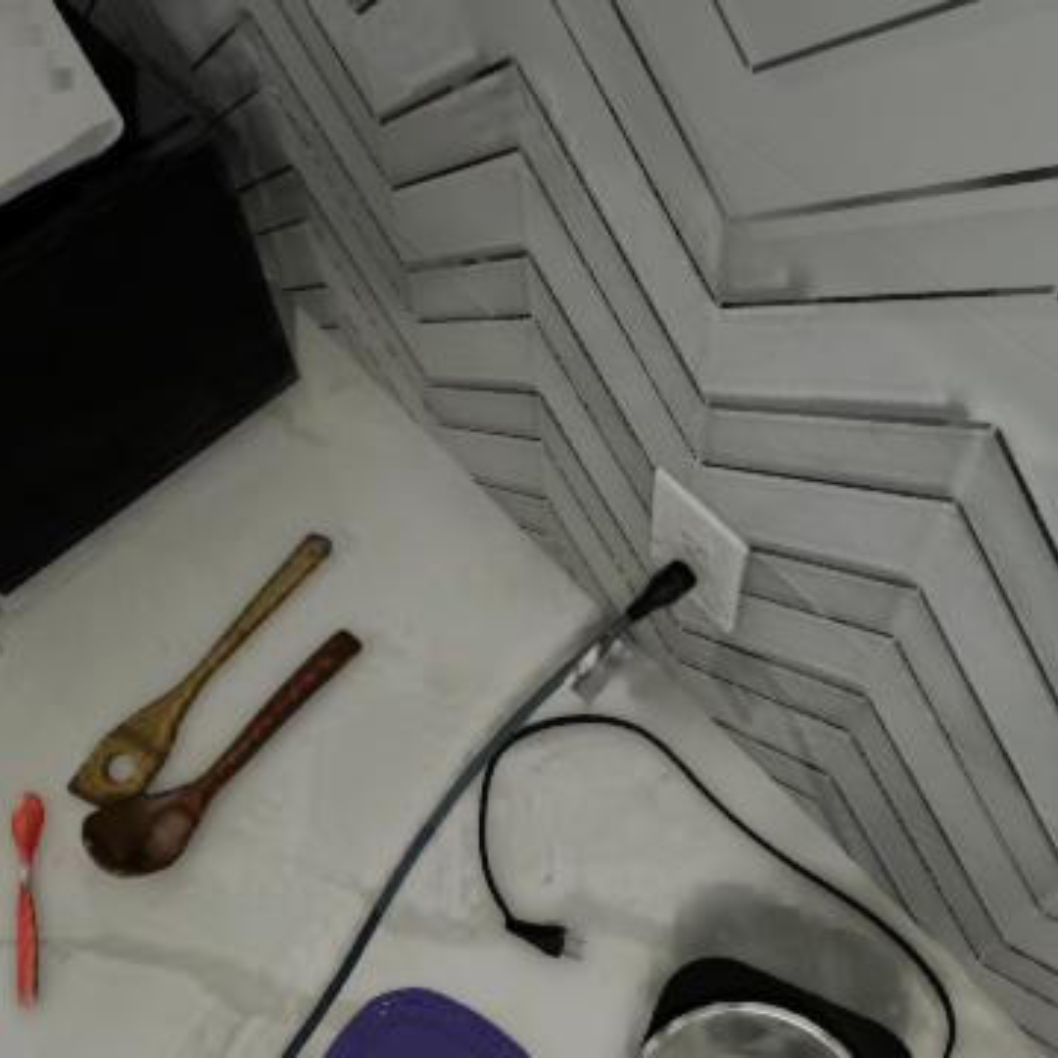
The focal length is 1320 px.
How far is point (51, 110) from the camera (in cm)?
96.0
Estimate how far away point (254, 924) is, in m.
1.020
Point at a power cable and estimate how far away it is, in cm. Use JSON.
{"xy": [589, 677], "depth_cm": 86.9}
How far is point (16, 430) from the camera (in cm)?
103.6
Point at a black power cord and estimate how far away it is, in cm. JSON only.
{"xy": [542, 936], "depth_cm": 97.3}
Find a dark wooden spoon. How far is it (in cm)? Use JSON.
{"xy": [130, 853], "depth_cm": 103.5}
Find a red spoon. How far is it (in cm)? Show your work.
Location: (33, 824)
Edges: (27, 793), (27, 1008)
Size in pixels = 1008 - 793 = 215 px
Actual size ≈ 16.9 cm
Depth = focal length · actual size / size in pixels = 1320 · 16.9 / 215 = 103.8 cm
